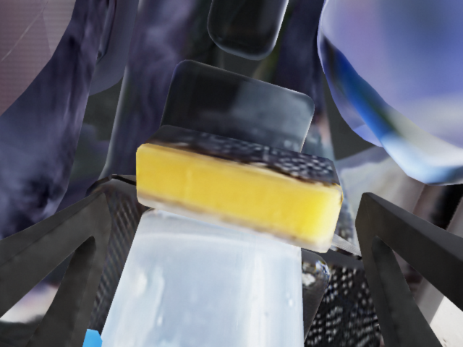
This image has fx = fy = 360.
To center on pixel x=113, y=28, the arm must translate left.
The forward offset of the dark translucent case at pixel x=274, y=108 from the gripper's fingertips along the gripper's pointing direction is 3.9 centimetres.
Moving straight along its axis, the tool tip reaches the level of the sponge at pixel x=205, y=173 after 0.8 centimetres.
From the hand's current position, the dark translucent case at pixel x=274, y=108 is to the right.
